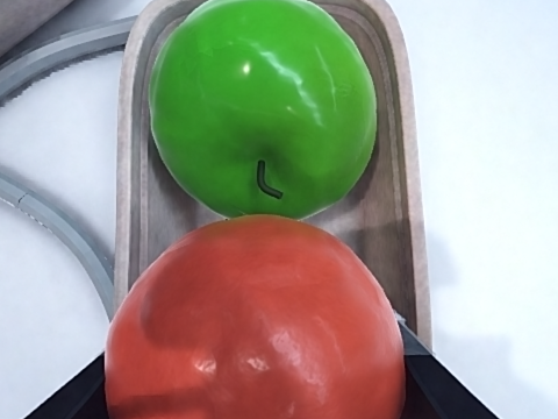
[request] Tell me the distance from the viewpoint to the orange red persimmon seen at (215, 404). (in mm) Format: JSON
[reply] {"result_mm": 64}
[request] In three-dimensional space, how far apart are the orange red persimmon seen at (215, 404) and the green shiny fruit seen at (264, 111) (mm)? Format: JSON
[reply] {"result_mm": 77}
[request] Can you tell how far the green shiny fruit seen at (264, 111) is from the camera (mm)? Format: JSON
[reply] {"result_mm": 108}
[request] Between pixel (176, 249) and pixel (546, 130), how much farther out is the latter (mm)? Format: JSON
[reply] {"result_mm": 90}
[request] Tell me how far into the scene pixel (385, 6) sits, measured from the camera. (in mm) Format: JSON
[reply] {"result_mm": 144}
